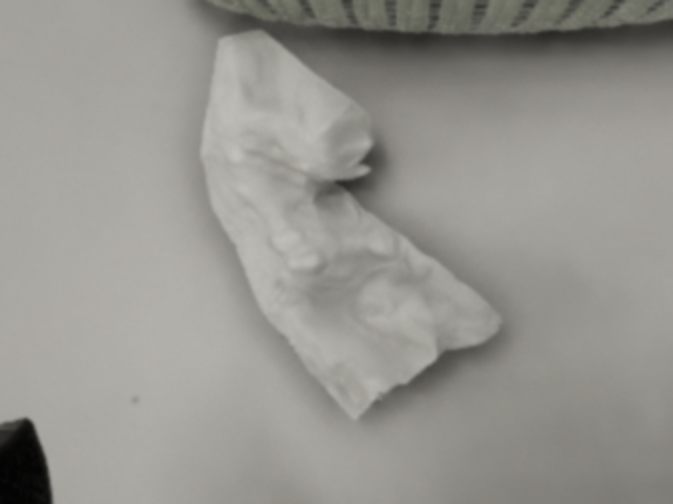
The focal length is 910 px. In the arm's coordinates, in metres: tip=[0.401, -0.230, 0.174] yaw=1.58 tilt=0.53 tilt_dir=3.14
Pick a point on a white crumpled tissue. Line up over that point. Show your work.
White crumpled tissue: pixel (259, 125)
Spot straight below the gripper: (411, 438)
Gap right in the image ≈ -0.035 m
Gap up in the image ≈ 0.074 m
Image right, in the arm's axes = (cos(yaw), sin(yaw)) = (cos(1.58), sin(1.58)) = (-0.009, 1.000)
Image up, in the arm's axes = (-sin(yaw), cos(yaw)) = (-1.000, -0.009)
Move = gap right × image right + gap up × image up = -0.035 × (-0.009, 1.000) + 0.074 × (-1.000, -0.009) = (-0.074, -0.036) m
Goal = tip + move = (0.401, -0.230) + (-0.074, -0.036) = (0.327, -0.266) m
Distance to move = √((-0.074)² + (-0.036)²) = 0.082 m
Lined up before moving (within 0.02 m)? 0.082 ≥ 0.02, so no
